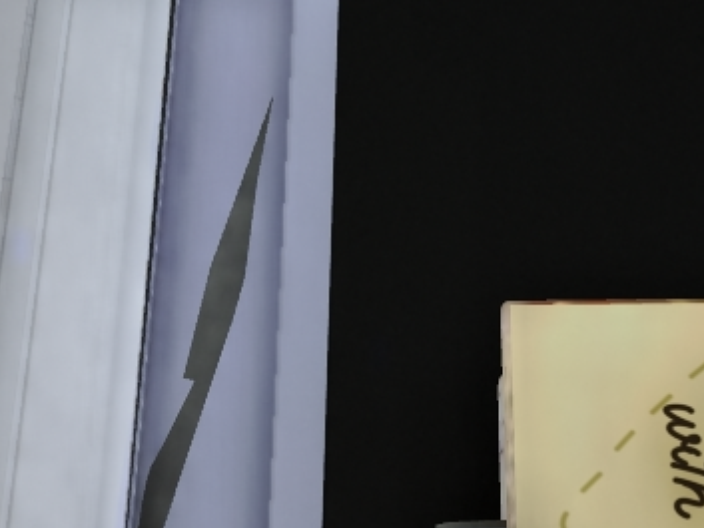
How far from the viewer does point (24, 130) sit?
0.220 meters

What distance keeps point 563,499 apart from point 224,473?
5.5cm

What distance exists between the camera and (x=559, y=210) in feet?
0.693

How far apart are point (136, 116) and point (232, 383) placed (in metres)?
0.042

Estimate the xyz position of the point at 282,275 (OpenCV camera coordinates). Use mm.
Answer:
(-9, 1, 209)

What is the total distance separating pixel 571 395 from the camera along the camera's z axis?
16.7 cm

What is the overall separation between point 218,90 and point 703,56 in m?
0.065

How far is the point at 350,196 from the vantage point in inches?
8.40

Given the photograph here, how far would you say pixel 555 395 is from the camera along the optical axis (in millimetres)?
167

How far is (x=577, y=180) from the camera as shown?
21.4 cm

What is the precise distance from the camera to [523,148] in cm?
21.6

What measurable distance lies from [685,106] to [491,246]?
0.033 m

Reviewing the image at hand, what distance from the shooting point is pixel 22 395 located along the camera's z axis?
20.2 cm

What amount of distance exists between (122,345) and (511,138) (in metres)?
0.056

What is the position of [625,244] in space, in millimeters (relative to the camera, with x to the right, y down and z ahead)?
(34, -2, 208)

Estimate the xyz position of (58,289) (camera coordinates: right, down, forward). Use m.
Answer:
(-0.036, 0.003, 0.212)

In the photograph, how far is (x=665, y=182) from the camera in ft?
0.699
